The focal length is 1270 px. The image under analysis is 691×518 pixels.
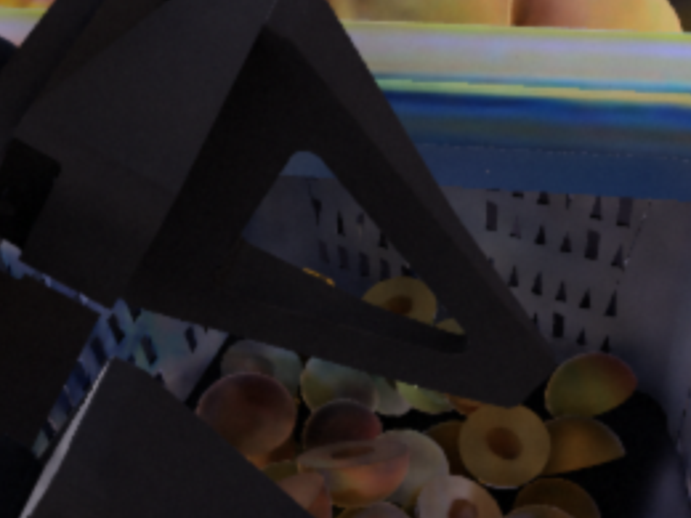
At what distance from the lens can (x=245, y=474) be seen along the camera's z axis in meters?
0.15

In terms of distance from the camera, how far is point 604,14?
326mm

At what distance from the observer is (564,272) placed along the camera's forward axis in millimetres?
708

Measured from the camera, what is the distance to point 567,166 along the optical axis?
316 mm

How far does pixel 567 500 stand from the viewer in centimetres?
66.5

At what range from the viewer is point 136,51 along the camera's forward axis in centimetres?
18.3

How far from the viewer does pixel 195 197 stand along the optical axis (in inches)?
8.74

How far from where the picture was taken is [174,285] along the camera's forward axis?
0.771 ft

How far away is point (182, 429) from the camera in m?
0.14
